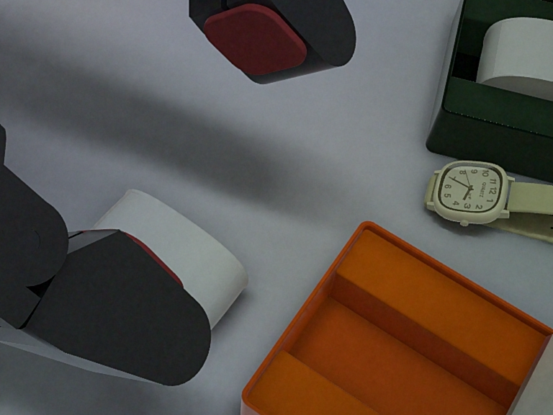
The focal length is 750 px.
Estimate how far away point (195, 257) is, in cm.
32.4
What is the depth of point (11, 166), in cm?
38.9
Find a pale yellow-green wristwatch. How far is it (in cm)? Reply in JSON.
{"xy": [485, 183], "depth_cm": 37.1}
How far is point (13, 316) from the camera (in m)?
0.173
